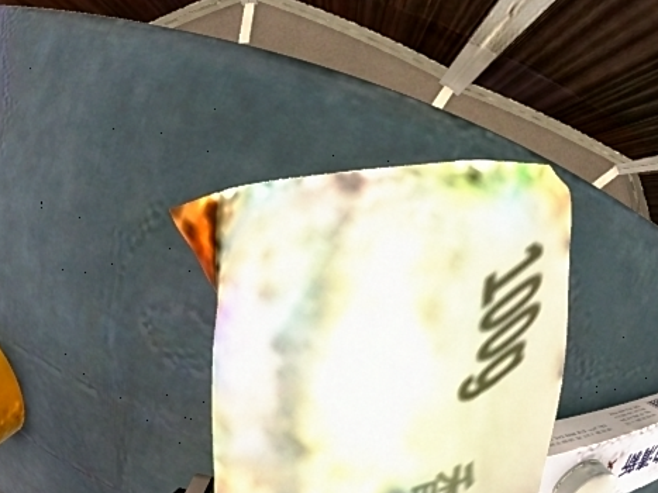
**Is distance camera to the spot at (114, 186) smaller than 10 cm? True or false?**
False

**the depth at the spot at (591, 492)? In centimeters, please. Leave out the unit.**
13.9

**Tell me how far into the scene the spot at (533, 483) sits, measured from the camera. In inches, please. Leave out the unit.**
2.6

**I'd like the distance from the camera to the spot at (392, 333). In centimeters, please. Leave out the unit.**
6.9

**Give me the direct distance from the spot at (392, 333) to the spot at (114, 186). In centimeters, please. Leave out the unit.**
19.2

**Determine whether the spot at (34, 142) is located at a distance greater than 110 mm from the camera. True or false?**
True

